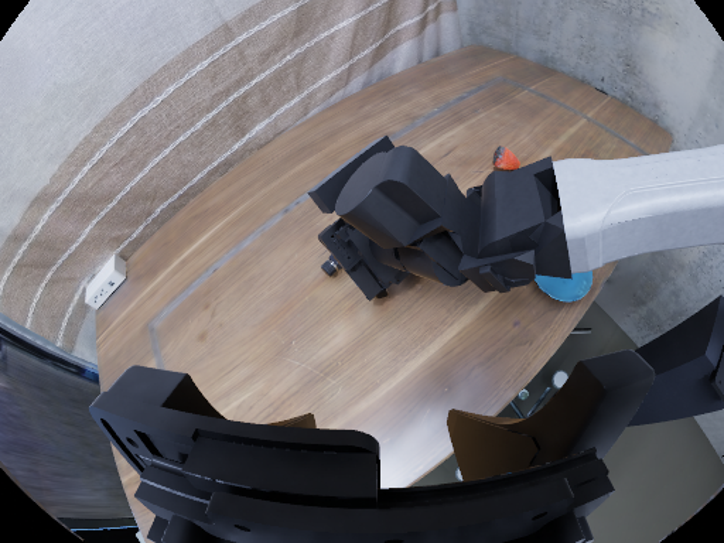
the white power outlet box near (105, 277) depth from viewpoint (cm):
53
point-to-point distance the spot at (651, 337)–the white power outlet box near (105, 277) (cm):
190
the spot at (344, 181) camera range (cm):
25
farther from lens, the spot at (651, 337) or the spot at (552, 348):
spot at (651, 337)
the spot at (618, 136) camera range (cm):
44
